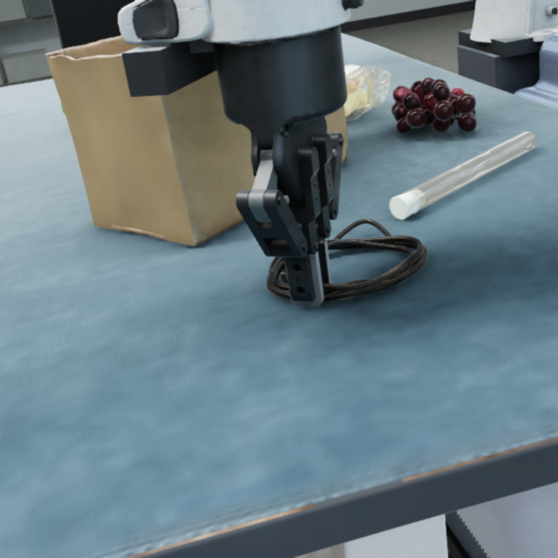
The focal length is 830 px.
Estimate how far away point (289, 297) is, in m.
0.551
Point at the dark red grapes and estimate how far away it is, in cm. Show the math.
Pixel: (419, 103)
Edge pixels: (433, 79), (434, 128)
Span in the image = √((434 − 433)² + (128 − 79)²) = 49 px
Physical span ≈ 5.1 cm
Depth = focal length × physical span ÷ span in the image = 830 × 5.1 ÷ 49 = 86.4 cm
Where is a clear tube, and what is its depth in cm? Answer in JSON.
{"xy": [462, 172], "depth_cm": 70.7}
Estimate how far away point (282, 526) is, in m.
0.362
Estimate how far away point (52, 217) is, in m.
0.795
